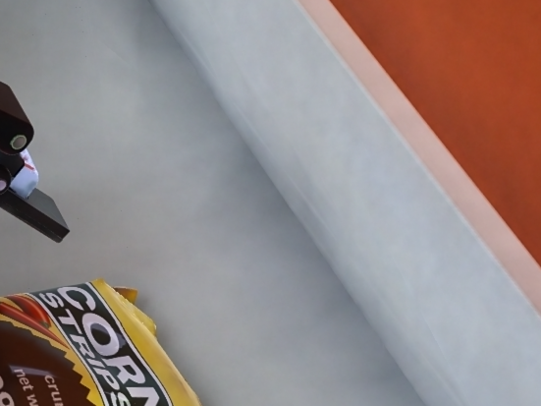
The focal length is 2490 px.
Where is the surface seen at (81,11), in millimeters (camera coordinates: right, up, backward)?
(-91, 93, -1204)

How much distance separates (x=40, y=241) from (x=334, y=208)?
0.421 ft

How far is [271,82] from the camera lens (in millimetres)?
1072

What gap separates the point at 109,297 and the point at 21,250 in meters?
0.088

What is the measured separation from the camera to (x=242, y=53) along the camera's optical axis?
1100 mm

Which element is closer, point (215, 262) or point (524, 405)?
point (524, 405)

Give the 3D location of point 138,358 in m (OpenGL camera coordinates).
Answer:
(-0.050, -0.059, -0.955)

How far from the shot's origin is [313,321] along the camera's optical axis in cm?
102.4

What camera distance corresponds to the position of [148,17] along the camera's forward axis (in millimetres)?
1201

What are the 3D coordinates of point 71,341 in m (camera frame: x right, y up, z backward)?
(-0.076, -0.053, -0.947)

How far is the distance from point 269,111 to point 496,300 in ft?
0.703

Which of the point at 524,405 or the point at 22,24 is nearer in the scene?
the point at 524,405

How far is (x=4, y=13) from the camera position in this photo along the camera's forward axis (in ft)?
3.940

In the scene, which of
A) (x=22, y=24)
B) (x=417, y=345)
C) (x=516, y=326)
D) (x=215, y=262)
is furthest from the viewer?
(x=22, y=24)

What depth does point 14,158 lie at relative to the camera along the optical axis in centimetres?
88.4

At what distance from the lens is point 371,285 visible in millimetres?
1013

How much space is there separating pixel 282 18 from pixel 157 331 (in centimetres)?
14.2

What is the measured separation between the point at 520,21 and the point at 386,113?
0.112m

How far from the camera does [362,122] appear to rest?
98.3 cm

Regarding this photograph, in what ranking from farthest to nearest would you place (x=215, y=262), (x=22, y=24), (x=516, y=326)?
(x=22, y=24) → (x=215, y=262) → (x=516, y=326)

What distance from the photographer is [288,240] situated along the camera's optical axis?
3.500ft

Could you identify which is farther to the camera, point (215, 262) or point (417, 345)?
point (215, 262)

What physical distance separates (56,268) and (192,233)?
6.2cm
